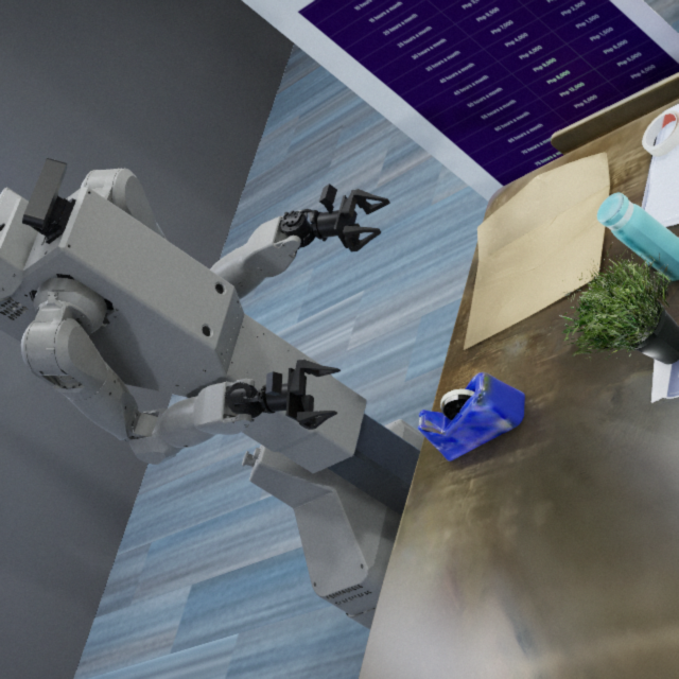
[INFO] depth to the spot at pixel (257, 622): 5.22 m
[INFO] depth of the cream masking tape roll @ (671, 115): 3.45 m
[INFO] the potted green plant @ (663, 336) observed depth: 3.01 m
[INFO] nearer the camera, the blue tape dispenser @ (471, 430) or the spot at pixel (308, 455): the blue tape dispenser @ (471, 430)
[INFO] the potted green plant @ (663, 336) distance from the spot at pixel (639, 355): 0.15 m
